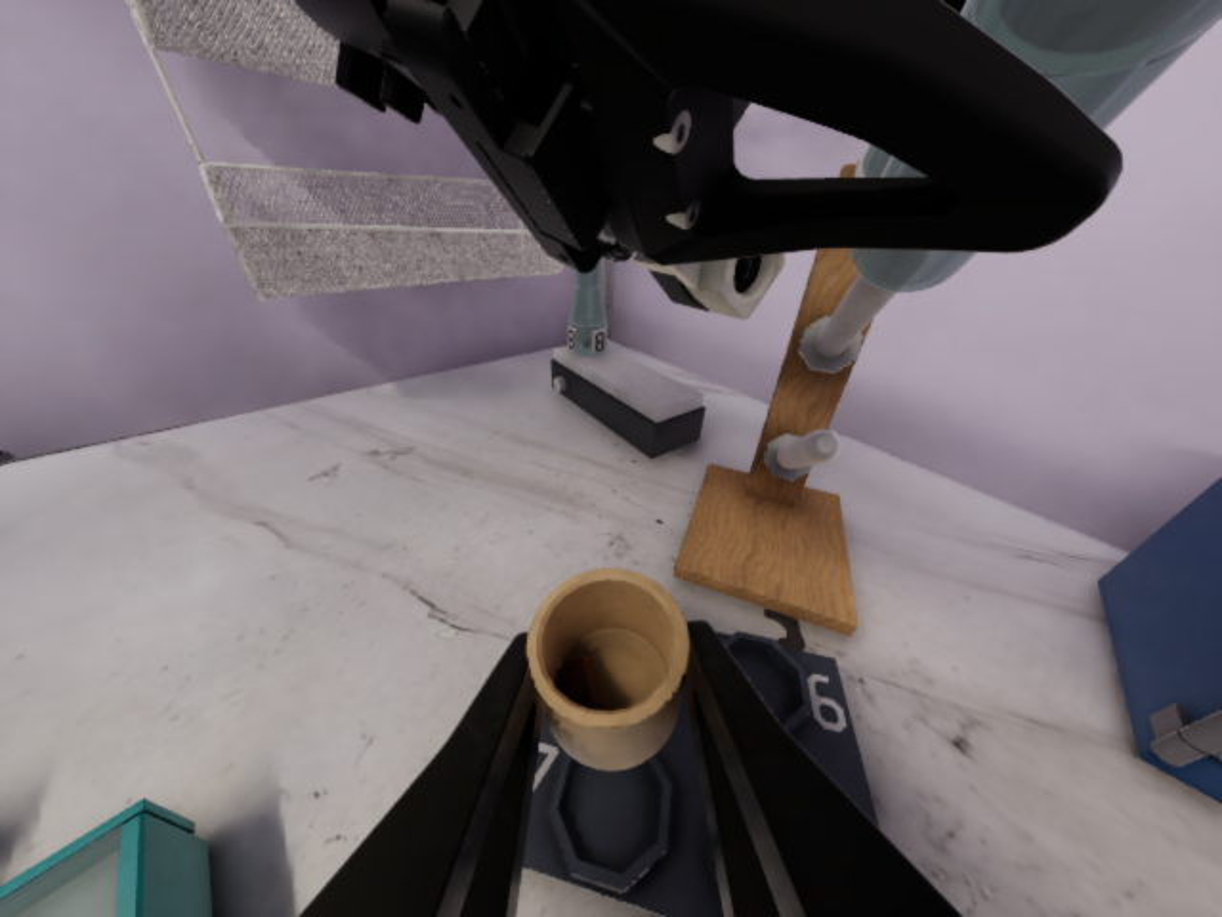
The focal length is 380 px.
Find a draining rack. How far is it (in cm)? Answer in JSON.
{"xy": [787, 568], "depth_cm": 25.4}
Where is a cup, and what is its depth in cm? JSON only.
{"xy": [638, 681], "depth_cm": 10.4}
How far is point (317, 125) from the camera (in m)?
0.398
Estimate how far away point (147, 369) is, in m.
0.406
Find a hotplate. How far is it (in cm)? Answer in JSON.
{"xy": [648, 411], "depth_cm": 35.9}
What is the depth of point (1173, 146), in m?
0.245
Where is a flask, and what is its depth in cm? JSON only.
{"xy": [594, 327], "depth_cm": 43.1}
